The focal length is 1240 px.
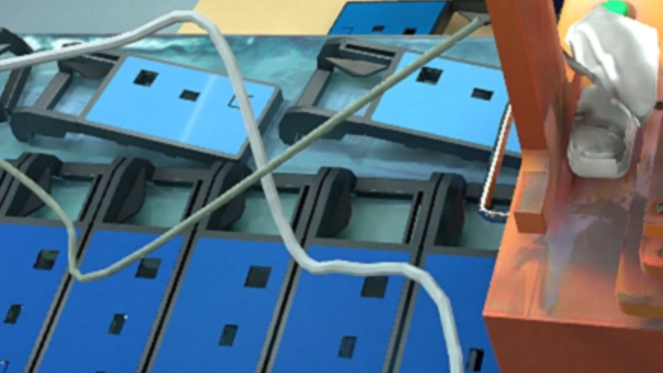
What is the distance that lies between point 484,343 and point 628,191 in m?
0.133

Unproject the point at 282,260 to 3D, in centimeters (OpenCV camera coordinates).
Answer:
(-3.0, 4.5, 77.3)

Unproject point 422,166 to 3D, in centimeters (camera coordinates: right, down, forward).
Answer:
(6.2, -1.4, 83.8)

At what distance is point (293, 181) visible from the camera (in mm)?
847

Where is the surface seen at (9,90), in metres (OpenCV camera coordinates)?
(-0.253, -0.076, 0.999)

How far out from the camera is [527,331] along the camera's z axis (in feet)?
1.945

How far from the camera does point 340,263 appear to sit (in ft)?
1.850

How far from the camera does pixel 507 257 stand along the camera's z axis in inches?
24.11

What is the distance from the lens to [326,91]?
0.913 metres

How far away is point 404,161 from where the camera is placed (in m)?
0.845

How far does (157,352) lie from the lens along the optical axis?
0.765m

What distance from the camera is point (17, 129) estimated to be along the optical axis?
37.55 inches

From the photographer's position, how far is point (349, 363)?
71.8cm
